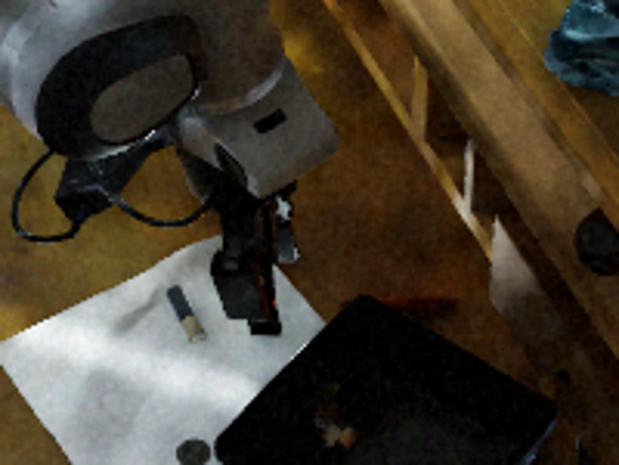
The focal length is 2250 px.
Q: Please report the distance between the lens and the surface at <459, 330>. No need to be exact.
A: 1.6 m
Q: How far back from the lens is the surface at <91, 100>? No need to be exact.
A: 1.3 m
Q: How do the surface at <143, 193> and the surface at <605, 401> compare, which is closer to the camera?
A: the surface at <605, 401>
